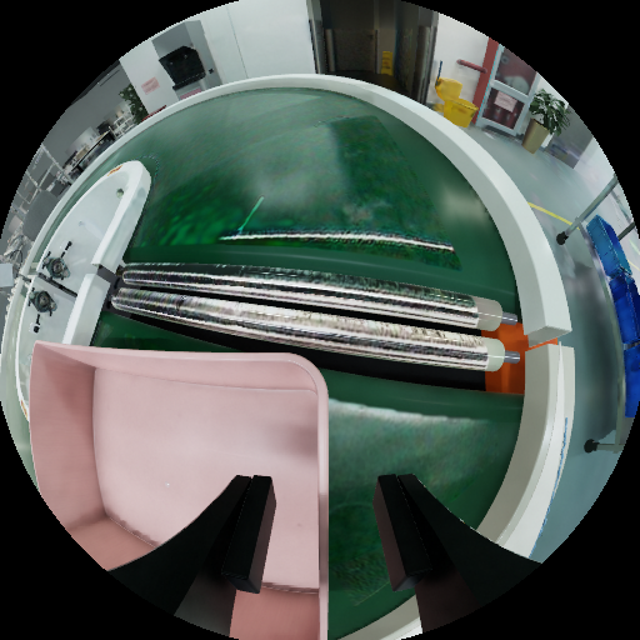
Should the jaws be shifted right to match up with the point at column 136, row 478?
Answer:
No.
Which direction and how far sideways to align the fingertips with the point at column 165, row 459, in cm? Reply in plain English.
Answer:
For the point at column 165, row 459: 14.5 cm to the left.
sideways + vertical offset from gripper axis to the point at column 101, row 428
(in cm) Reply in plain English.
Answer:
To line the gripper up with the point at column 101, row 428 in its own frame, it should move 26.4 cm to the left and 7.2 cm down.
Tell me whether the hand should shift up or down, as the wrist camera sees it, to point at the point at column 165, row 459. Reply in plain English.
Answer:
Down, in its own frame.
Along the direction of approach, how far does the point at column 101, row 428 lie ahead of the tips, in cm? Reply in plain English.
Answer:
About 7.2 cm along the axis.
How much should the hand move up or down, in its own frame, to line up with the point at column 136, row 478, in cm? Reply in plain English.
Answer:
That's 10.6 cm down, gripper frame.
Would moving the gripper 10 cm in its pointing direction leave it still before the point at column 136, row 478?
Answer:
No.
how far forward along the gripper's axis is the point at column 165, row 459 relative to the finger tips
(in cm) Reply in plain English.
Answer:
Approximately 6.1 cm.
